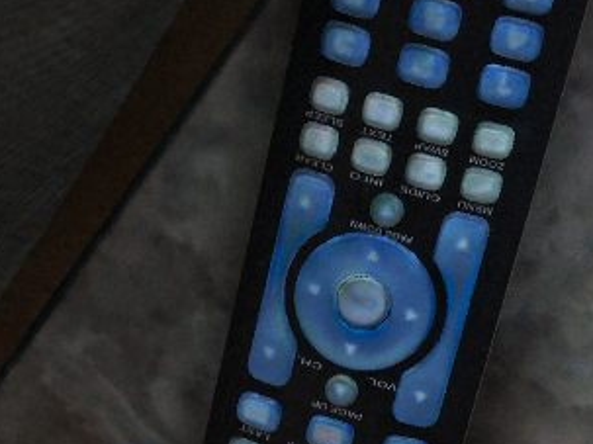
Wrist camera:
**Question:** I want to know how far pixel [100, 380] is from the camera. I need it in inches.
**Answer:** roughly 11.6 inches

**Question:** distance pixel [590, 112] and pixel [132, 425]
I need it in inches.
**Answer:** roughly 4.6 inches

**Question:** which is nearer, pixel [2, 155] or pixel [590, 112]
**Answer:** pixel [2, 155]

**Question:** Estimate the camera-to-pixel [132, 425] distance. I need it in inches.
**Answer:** roughly 11.6 inches

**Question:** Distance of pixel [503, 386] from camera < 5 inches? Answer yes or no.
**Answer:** no

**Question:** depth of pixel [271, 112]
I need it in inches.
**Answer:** roughly 10.7 inches

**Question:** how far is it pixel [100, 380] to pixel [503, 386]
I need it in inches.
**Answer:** roughly 3.3 inches

